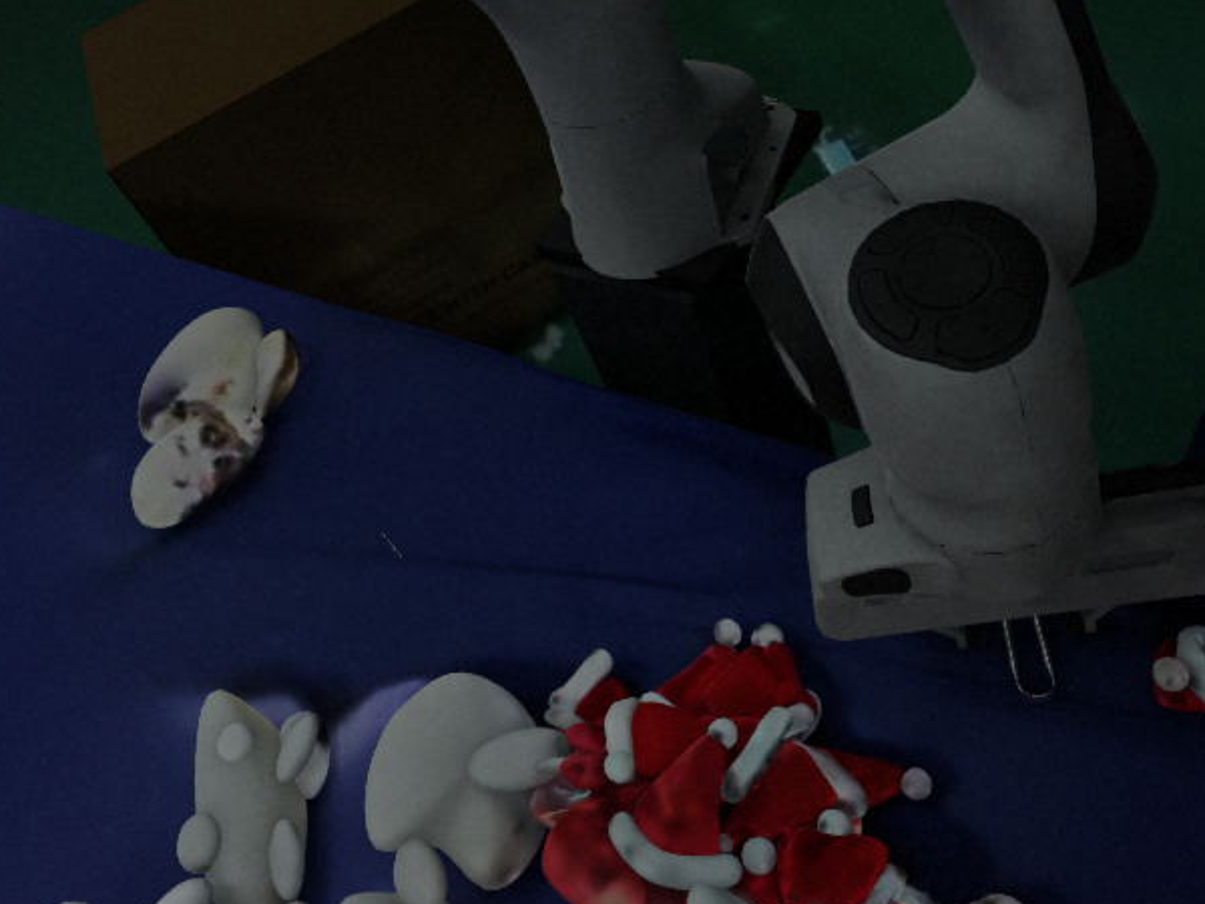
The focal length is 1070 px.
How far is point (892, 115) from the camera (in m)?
1.937
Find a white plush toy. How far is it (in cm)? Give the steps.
Position in the image: (450, 746)
Endpoints: (439, 847), (499, 685)
Apparent size = sqrt((499 - 439)**2 + (847 - 685)**2) = 173 px
Real size ~ 10.0 cm
Depth = focal length * real size / apparent size = 1070 * 10.0 / 173 = 61.8 cm
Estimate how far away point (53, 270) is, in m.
1.159
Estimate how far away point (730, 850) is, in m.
0.503
